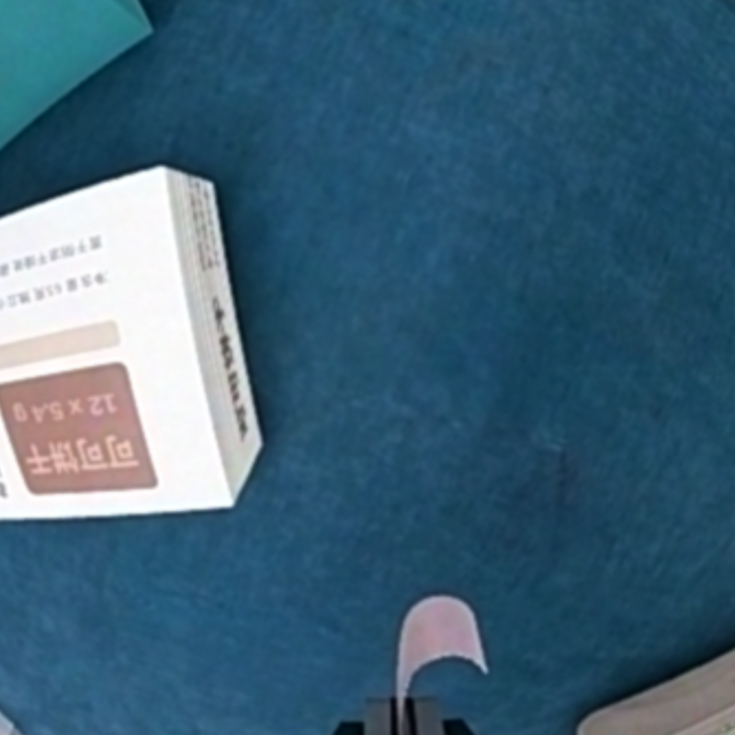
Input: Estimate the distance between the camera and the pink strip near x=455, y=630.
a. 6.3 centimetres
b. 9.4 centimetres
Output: b
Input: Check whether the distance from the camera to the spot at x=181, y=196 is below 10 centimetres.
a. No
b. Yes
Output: a
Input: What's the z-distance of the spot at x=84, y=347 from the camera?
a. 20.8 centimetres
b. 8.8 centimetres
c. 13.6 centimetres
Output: c
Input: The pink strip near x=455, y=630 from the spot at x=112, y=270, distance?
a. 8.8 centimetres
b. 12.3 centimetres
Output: b
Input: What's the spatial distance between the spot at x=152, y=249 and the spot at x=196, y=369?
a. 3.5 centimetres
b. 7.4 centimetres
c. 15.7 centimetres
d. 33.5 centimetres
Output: a
